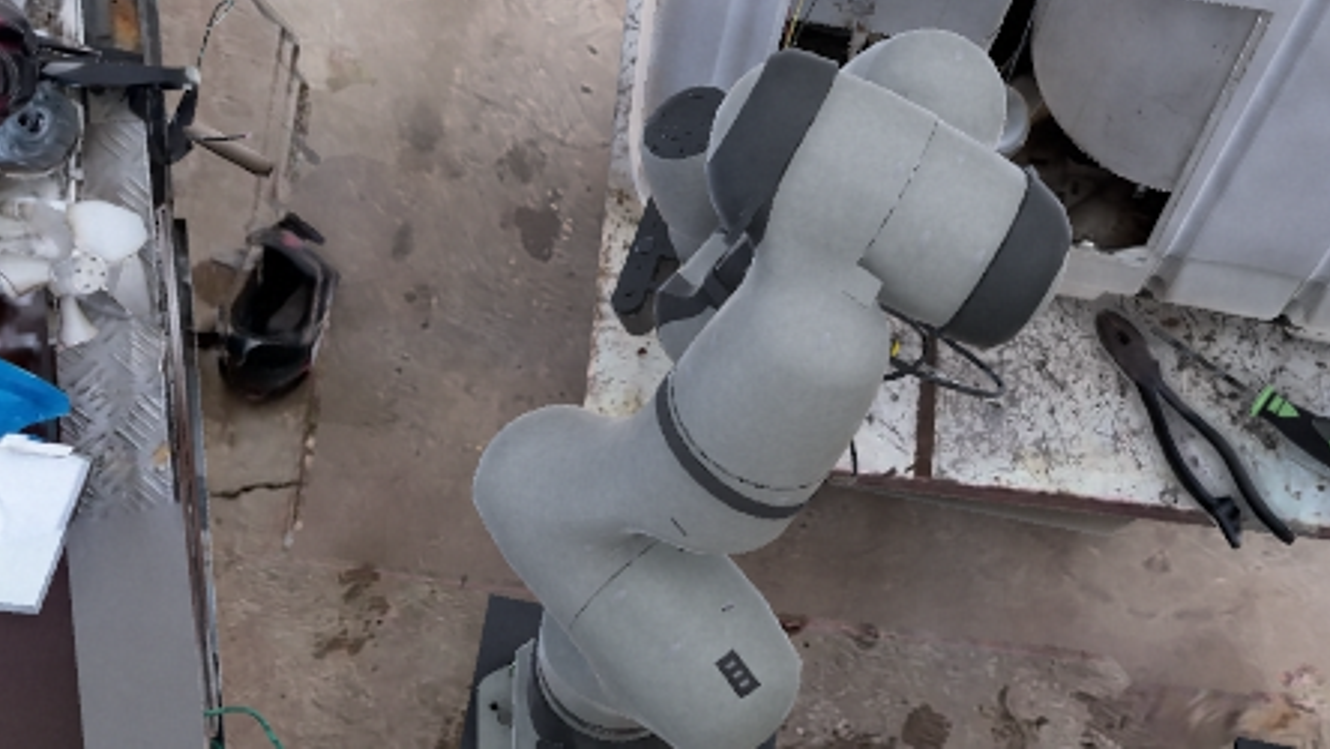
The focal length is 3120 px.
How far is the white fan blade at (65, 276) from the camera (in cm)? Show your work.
Real span ≈ 11.2 cm
Opposite edges: (9, 299), (140, 247)
Span in the image = √((140 - 9)² + (299 - 247)²) = 141 px
Distance = focal length · real span / span in the image = 3120 · 11.2 / 141 = 247.8 cm
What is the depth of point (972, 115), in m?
1.844
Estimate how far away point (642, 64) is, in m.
2.345
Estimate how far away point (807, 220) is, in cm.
176.4
